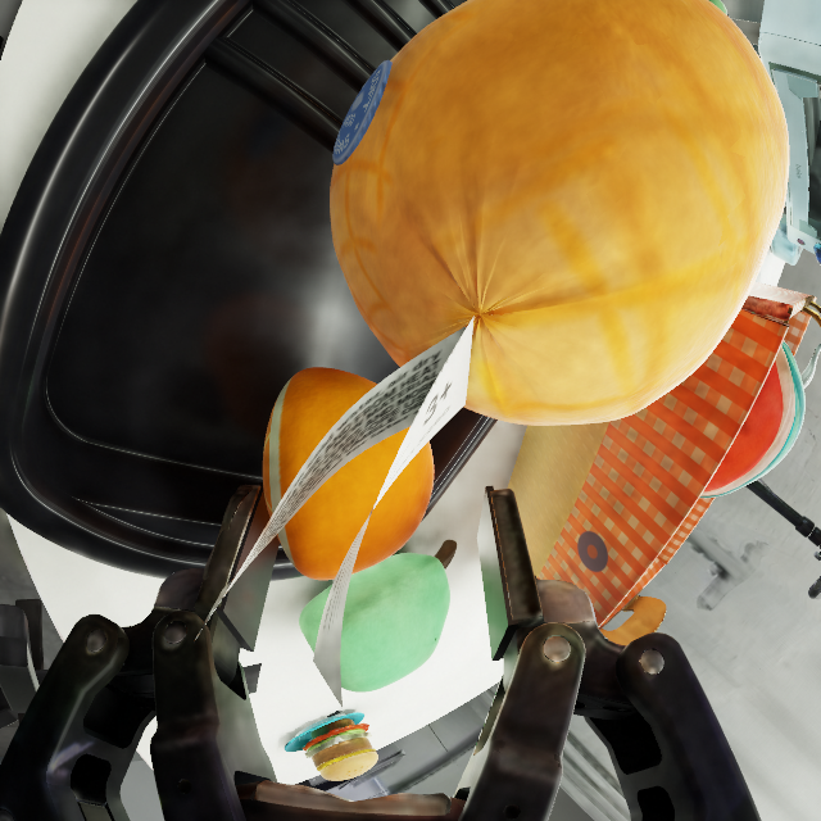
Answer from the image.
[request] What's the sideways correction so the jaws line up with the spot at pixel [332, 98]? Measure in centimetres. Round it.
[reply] 1 cm to the left
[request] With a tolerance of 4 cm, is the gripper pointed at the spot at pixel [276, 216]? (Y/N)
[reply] N
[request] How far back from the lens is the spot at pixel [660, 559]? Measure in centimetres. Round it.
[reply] 31 cm
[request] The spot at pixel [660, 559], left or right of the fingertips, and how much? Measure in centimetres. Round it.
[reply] 24 cm to the right
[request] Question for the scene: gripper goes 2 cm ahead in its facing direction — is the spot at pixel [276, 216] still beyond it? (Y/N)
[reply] Y
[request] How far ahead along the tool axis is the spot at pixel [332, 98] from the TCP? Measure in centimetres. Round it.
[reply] 4 cm
